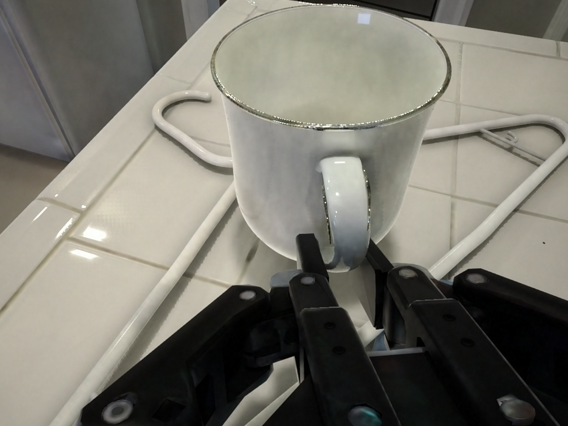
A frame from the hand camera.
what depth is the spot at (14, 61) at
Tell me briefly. Close to 1194 mm.
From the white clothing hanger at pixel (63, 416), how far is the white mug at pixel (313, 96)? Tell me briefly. Around 182 mm, point to point.
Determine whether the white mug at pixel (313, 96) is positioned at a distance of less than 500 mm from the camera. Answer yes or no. Yes.
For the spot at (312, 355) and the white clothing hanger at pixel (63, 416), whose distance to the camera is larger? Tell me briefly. The white clothing hanger at pixel (63, 416) lies farther out.
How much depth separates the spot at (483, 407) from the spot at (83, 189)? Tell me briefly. 203 mm.
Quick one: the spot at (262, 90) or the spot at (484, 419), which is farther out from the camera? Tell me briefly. The spot at (262, 90).
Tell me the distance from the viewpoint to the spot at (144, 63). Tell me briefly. 1743 mm from the camera.
